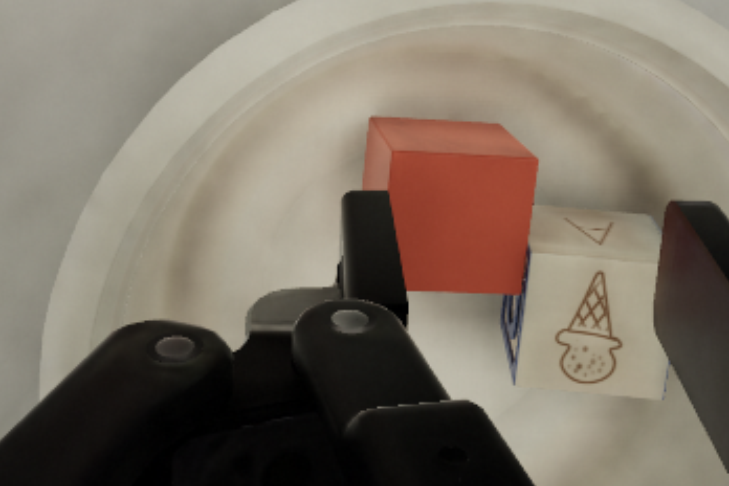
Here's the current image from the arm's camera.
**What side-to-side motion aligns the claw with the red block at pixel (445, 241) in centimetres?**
Left by 0.5 centimeters.

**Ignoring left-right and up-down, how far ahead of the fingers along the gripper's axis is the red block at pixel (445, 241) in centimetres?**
About 5.1 centimeters.

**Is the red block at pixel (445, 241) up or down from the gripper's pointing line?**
Down.

